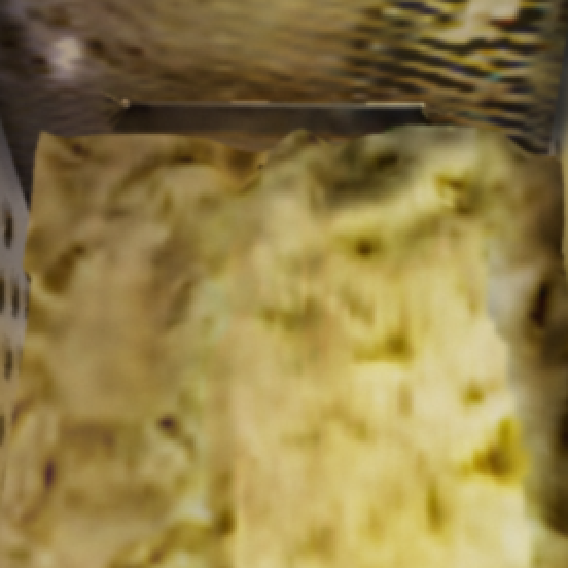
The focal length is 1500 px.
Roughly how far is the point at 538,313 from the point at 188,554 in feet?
0.105

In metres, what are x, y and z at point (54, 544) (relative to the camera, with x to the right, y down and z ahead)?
(-0.016, 0.019, 0.109)

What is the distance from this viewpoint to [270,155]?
0.389 ft

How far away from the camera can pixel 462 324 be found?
0.114 m

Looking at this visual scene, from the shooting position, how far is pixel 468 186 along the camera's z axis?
4.73 inches

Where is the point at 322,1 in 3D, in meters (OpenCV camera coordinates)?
(0.003, -0.020, 0.106)

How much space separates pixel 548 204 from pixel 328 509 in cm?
3.0

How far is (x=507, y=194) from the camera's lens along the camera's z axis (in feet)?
0.385

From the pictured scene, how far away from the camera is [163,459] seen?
0.363ft

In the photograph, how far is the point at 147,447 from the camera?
111 millimetres

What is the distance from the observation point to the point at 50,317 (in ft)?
0.380

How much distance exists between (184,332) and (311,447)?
0.013 metres

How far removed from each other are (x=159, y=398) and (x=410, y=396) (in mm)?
19

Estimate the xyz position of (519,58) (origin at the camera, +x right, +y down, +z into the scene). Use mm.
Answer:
(18, -17, 114)

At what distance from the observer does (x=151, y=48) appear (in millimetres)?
115

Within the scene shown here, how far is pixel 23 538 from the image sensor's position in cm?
10.9
